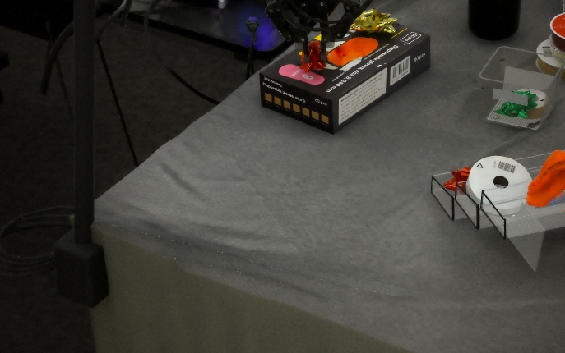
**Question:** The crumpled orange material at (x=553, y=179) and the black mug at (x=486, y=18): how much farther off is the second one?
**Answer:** About 0.49 metres

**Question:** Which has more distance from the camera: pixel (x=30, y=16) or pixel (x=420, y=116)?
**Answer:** Pixel (x=30, y=16)

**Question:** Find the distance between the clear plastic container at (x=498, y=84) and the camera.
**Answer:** About 2.50 metres

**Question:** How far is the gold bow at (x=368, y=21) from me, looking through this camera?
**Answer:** About 2.63 metres

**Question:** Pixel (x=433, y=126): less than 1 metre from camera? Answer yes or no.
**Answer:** No

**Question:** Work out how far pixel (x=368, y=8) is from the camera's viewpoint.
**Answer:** About 2.85 metres

